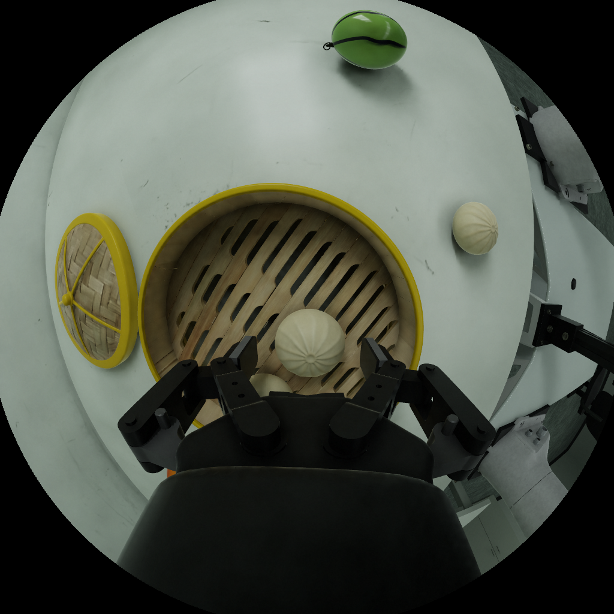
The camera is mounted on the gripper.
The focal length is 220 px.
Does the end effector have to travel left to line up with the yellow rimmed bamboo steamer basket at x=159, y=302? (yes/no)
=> yes
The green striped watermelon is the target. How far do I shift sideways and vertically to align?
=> right: 49mm / up: 268mm
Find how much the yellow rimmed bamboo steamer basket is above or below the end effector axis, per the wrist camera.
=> up: 30mm
